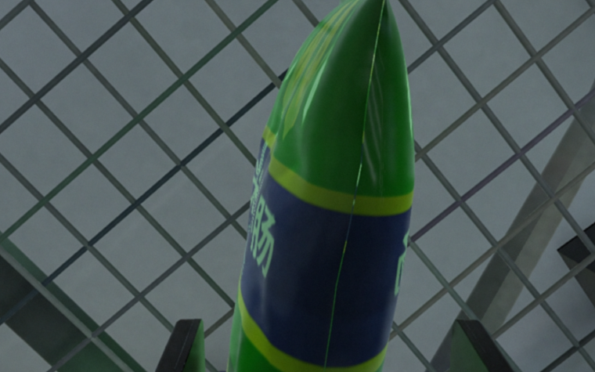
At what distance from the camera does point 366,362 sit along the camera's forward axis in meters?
0.143

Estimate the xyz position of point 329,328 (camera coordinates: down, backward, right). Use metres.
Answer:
(0.032, -0.135, 0.007)

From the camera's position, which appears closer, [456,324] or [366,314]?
[366,314]

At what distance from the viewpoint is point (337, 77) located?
0.125 meters

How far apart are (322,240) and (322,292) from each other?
0.48 inches

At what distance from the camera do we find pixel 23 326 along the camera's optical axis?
0.267 meters

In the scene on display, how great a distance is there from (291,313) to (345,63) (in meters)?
0.057

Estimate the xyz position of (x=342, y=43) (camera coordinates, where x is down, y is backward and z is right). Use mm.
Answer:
(-30, -126, 9)

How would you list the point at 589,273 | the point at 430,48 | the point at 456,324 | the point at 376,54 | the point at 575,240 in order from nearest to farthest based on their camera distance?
the point at 376,54 < the point at 456,324 < the point at 430,48 < the point at 589,273 < the point at 575,240

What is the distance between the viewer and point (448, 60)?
8.97 inches

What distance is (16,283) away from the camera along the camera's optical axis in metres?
0.263

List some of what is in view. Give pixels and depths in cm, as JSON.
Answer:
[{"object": "gray shopping cart", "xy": [48, 305], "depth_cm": 26.7}, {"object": "green sausage bag", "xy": [296, 259], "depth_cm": 13.5}]

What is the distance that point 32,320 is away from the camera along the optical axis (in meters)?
0.267

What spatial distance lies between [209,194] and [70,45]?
7.6 centimetres

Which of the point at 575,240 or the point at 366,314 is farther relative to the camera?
the point at 575,240

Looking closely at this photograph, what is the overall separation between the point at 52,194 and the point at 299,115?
13.9cm

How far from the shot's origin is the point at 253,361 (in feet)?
0.496

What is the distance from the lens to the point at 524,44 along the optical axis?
0.227m
